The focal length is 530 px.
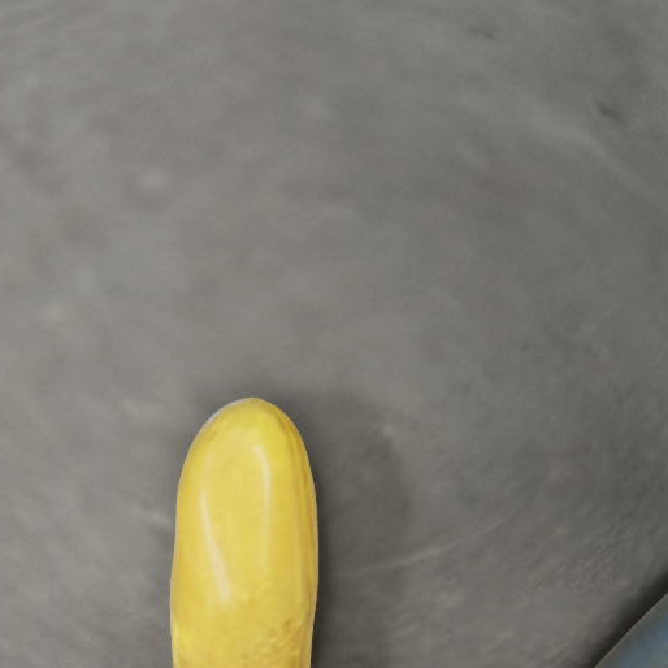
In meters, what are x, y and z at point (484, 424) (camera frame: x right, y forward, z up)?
(0.041, 0.137, -0.023)

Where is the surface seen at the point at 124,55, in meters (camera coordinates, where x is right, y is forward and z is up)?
(-0.048, 0.114, 0.073)

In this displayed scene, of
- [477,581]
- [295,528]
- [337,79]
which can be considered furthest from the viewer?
[477,581]

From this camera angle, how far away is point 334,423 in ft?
0.43

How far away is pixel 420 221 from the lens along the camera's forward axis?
129 millimetres

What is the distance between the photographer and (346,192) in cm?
12.5

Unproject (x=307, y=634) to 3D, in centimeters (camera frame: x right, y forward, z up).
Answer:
(-0.5, 10.3, -6.6)

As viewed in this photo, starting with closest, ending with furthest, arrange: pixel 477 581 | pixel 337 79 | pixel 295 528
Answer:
pixel 295 528 < pixel 337 79 < pixel 477 581

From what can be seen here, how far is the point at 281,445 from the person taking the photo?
103 mm

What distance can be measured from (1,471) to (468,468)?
0.13 metres

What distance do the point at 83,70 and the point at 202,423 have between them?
9.6 centimetres

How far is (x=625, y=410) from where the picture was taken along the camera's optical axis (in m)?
0.14

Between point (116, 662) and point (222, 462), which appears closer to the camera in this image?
point (222, 462)

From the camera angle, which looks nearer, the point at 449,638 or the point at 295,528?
the point at 295,528

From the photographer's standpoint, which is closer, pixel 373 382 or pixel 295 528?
pixel 295 528

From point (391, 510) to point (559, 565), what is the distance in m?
0.06

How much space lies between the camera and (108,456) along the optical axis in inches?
4.86

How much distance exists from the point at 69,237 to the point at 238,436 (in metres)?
0.07

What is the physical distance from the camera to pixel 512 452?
139mm

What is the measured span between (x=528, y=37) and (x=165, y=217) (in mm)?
110

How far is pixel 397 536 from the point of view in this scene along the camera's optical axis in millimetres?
137

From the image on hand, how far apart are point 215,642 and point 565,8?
19.2 cm

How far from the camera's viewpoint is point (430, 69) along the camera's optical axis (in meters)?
0.12
